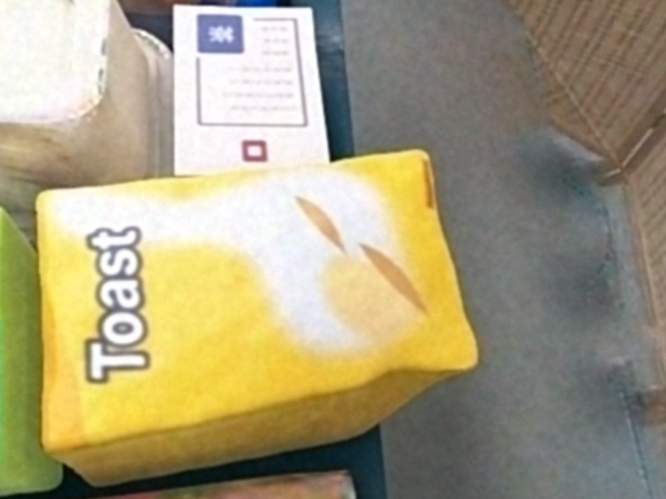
Hey, how wide's the yellow snack box at (272, 365) (centimeters)?
Answer: 14.7 cm
So how far away from us is the yellow snack box at (272, 365) in this picture (centimeters)?
Answer: 22.9 cm
